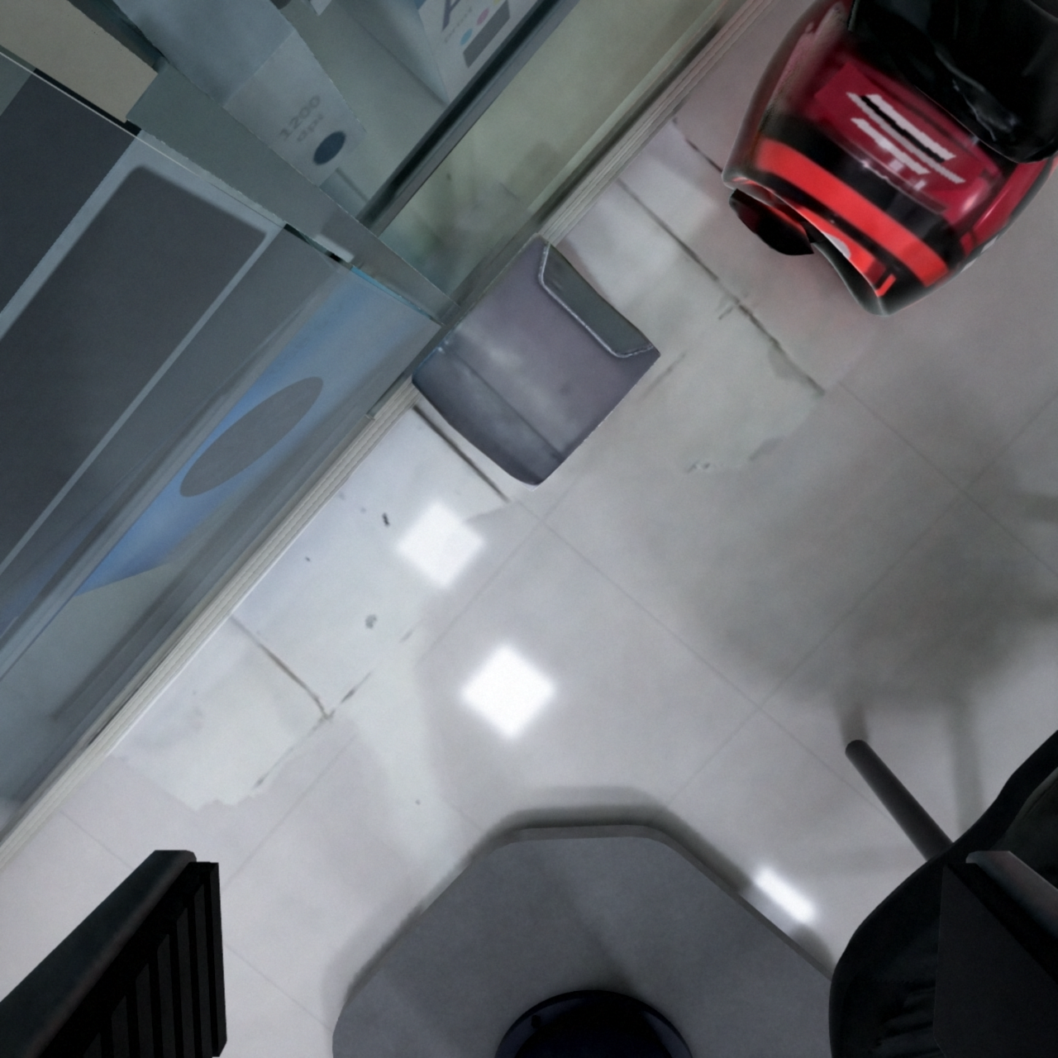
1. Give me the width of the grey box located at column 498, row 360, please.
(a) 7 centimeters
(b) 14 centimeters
(b)
